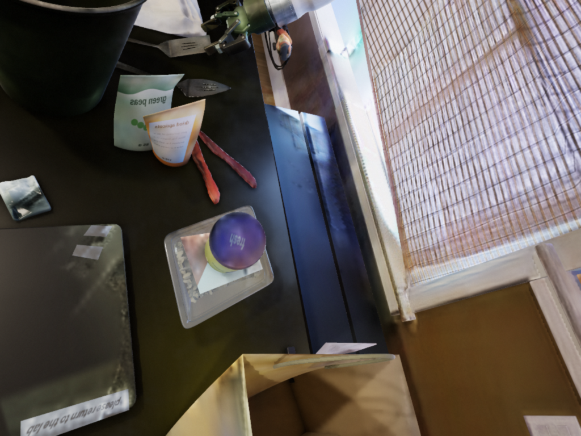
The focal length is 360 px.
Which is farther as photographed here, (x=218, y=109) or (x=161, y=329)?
(x=218, y=109)

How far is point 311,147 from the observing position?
4.597ft

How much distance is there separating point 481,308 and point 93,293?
941 mm

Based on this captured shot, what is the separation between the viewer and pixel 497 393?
0.927 m

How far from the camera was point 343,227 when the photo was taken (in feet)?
4.271

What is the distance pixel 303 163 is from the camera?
1.344 m

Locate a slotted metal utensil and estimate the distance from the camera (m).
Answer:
[172,50], 0.837 m

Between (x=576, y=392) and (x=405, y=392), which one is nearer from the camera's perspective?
(x=405, y=392)

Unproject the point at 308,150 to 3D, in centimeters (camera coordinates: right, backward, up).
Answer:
(7.3, -140.2, 26.8)

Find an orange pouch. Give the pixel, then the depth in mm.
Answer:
(177,134), 610 mm

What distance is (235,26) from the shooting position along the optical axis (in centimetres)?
79.9

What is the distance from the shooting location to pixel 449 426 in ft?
3.418

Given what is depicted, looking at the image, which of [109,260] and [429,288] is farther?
[429,288]

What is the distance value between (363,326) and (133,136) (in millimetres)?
888

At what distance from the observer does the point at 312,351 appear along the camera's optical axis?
40.60 inches

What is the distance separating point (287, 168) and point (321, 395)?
851mm

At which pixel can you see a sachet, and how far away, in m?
(27,199), 0.553 m

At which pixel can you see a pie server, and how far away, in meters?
(190, 87), 0.818 meters

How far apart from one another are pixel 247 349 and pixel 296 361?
1.078 ft

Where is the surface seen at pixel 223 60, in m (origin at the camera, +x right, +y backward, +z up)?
(-0.172, -0.915, 0.406)

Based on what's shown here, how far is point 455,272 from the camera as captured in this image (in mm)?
1036

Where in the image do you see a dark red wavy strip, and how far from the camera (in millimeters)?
(248, 177), 784 millimeters
